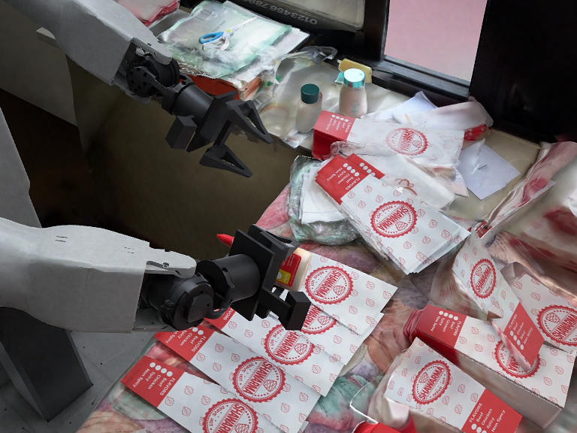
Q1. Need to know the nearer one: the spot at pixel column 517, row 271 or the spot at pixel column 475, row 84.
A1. spot at pixel column 517, row 271

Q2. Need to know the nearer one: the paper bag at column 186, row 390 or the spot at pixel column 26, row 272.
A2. spot at pixel column 26, row 272

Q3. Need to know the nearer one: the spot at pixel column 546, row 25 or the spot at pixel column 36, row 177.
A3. spot at pixel column 546, row 25

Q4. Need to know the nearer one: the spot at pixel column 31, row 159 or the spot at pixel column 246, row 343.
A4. spot at pixel column 246, row 343

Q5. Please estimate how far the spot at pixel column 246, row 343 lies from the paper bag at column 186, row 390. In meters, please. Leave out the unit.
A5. 0.113

